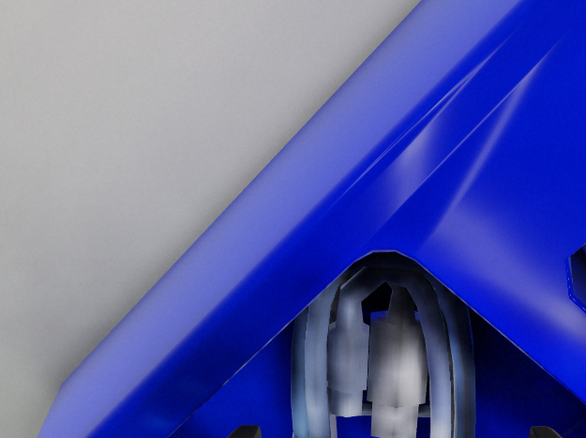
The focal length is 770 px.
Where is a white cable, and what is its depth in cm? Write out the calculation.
Pixel: (341, 343)
Opposite edges: (290, 401), (475, 401)
Span in the image = 475 - 290 = 185 px
True span ≈ 2.9 cm
Distance from the camera = focal length · true span / span in the image = 770 · 2.9 / 185 = 12.1 cm
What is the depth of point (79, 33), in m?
0.107
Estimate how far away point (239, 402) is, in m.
0.132
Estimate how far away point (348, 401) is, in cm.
12.1
